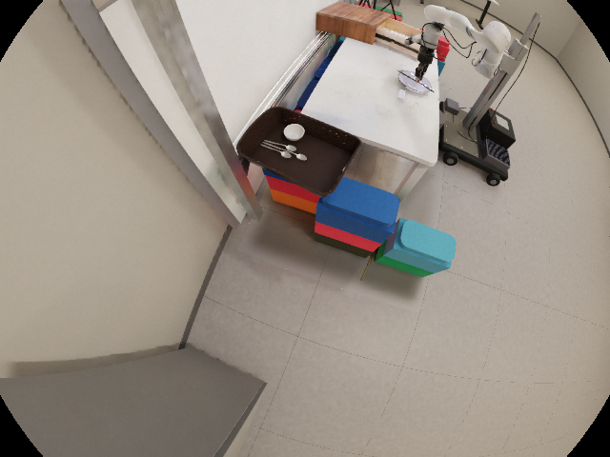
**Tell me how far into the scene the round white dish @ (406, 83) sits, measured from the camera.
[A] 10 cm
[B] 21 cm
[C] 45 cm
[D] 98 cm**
[D]

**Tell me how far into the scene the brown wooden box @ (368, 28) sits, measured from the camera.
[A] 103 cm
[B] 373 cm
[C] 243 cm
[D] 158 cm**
[A]

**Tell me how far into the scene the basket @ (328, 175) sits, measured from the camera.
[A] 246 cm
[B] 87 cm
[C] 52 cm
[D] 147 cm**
[B]

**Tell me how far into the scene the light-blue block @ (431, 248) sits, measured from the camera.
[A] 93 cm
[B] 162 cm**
[A]

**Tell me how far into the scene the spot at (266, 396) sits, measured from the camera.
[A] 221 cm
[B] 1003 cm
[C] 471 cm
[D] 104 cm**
[D]

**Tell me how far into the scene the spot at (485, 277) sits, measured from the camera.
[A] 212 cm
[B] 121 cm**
[B]

